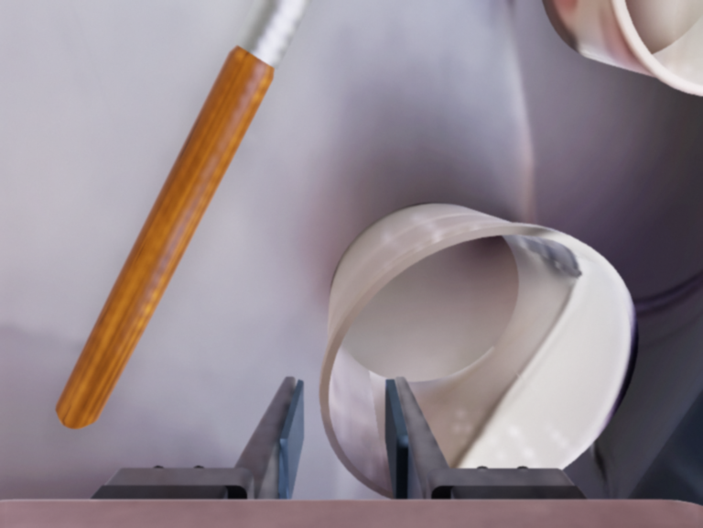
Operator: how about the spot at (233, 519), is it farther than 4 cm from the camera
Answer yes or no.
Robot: yes
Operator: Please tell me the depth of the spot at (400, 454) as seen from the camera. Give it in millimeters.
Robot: 127 mm from the camera.
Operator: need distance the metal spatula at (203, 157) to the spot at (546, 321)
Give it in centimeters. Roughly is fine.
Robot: I get 18 cm.
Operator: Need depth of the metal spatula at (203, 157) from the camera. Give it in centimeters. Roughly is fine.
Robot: About 20 cm from the camera.
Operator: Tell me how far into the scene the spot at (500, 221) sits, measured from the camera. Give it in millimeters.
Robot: It's roughly 194 mm from the lens.
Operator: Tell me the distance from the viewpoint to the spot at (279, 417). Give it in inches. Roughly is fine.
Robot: The camera is 5 in from the spot at (279, 417).
